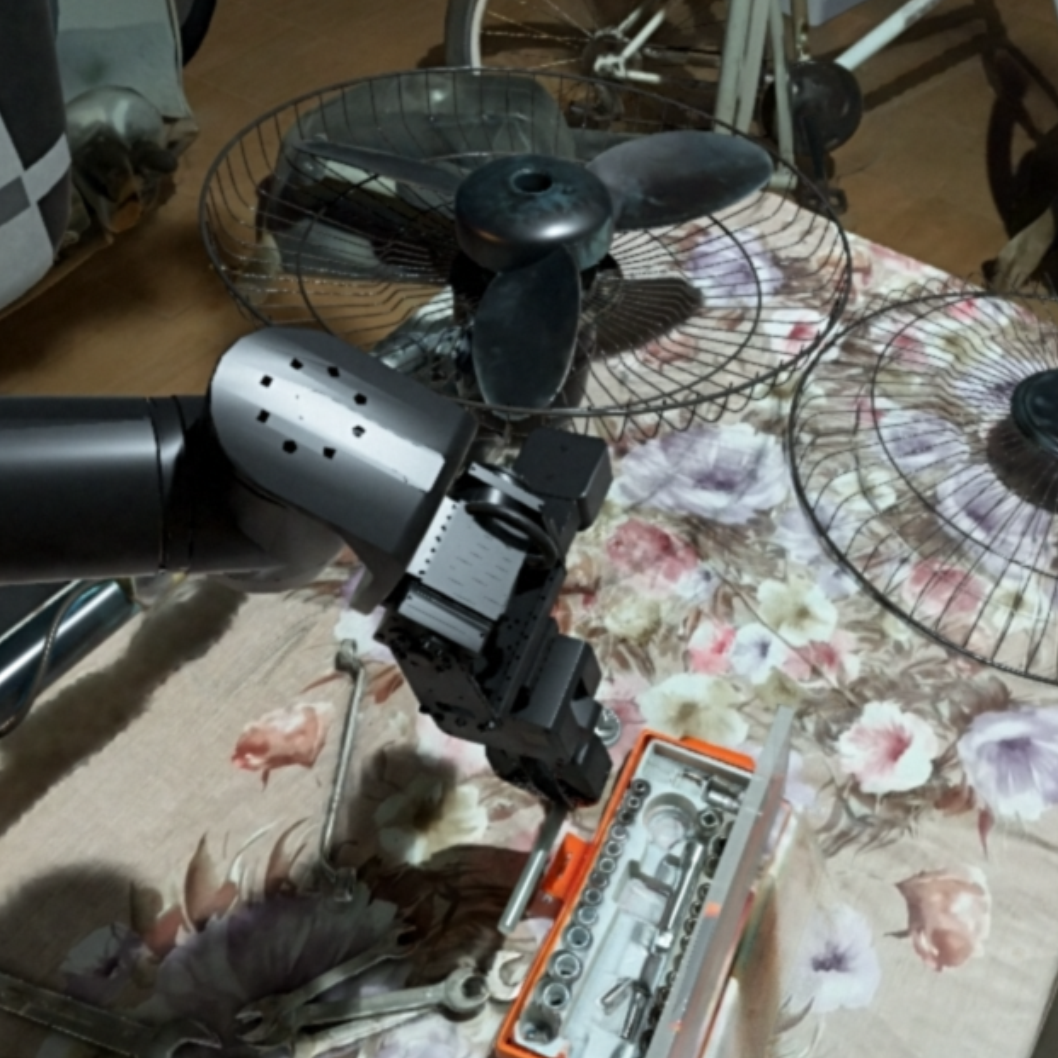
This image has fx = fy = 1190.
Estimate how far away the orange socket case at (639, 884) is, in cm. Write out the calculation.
True size ≈ 12.9 cm
Endpoints: (555, 854), (739, 920)
Apparent size = √((739 - 555)² + (920 - 854)²) = 195 px
Depth = focal length × true size / apparent size = 1190 × 12.9 / 195 = 78.7 cm
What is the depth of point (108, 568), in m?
0.477
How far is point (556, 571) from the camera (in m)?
0.620
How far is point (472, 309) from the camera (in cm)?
95.7
